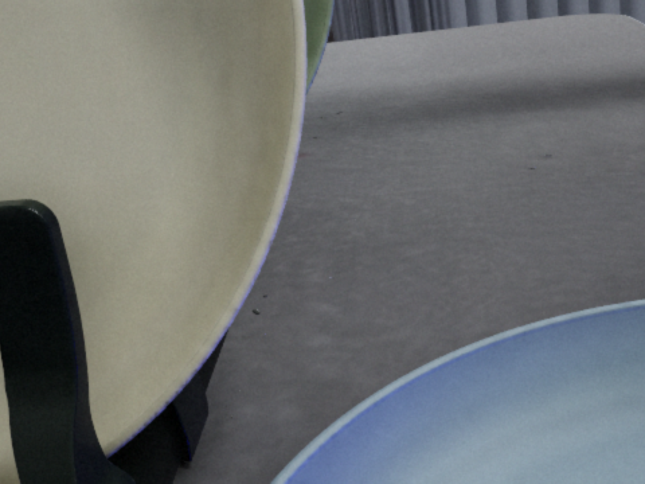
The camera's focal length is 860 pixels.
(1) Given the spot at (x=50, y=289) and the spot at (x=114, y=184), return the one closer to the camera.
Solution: spot at (x=50, y=289)
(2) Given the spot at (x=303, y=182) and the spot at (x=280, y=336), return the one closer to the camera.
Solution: spot at (x=280, y=336)
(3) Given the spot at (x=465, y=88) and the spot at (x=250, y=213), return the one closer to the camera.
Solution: spot at (x=250, y=213)
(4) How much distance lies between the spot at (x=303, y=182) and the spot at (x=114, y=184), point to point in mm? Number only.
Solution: 222
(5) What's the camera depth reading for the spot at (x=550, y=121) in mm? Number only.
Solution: 461
